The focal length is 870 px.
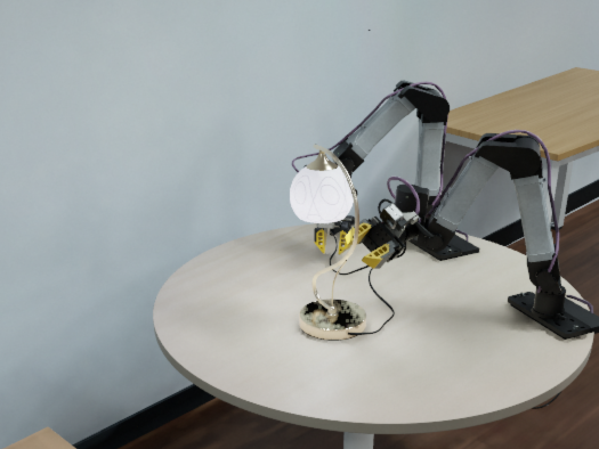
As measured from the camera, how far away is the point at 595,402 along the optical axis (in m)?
3.082

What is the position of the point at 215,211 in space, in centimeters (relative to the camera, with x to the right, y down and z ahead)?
(-27.3, -4.2, 282.2)

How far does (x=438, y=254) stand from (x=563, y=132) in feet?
4.113

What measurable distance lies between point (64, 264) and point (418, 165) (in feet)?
3.315

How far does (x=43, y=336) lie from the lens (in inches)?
96.15

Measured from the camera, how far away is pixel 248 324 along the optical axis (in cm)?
200.4

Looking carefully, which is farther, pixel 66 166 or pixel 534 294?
pixel 66 166

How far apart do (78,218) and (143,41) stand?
0.523 m

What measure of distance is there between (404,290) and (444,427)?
0.554 metres

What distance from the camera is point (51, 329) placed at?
8.062 ft

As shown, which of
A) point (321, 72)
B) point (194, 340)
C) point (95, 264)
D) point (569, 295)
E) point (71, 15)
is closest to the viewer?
point (194, 340)

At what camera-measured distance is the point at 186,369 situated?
1.817 metres

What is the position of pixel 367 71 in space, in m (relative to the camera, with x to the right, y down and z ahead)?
(0.236, -0.539, 3.201)

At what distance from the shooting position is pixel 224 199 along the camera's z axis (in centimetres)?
283.9

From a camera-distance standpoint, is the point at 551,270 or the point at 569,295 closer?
the point at 551,270

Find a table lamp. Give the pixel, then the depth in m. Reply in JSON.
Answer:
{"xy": [324, 319], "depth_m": 1.968}

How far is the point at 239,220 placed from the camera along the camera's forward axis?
2.916m

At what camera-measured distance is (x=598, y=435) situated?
2901 mm
